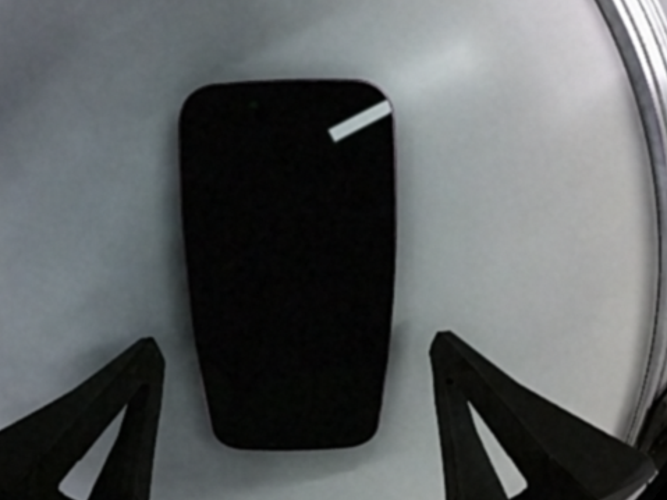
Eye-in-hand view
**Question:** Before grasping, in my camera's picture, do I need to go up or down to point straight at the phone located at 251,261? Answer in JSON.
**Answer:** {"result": "up"}

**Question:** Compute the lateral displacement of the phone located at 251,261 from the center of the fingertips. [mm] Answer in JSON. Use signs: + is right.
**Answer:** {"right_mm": -14}

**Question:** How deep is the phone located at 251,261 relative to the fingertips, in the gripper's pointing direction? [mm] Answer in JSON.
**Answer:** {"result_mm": 20}

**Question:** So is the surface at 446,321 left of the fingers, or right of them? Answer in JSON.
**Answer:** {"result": "right"}

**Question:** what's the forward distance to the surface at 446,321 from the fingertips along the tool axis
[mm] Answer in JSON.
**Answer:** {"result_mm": 18}

